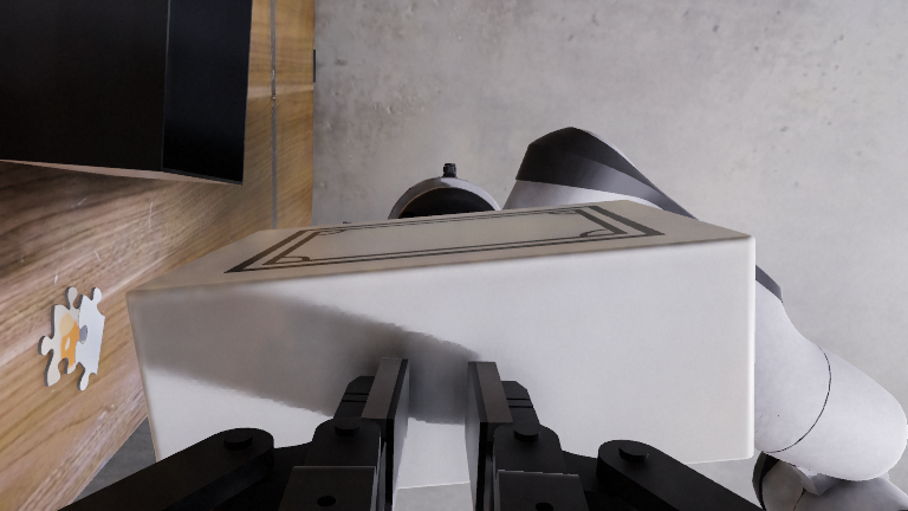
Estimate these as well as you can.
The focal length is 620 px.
Does reaching the surface at (67, 431) mean moving the hand left or right? Use a full sentence.

To reach the surface at (67, 431), the hand has to go left.

How far ahead along the tool axis is the surface at (653, 415) from the TCP? Use a full sentence.

In the pointing direction, the distance still to close between the jaws and the surface at (653, 415) is 0.8 cm.

What's the forward offset of the surface at (36, 175) from the fingertips along the tool axis? Use a full sentence.

In the gripper's forward direction, the gap from the tips to the surface at (36, 175) measures 16.8 cm.

left/right distance from the fingertips to the surface at (653, 415)
Use a full sentence.

I need to move sideways to line up with the surface at (653, 415), and the move is 5.6 cm to the right.

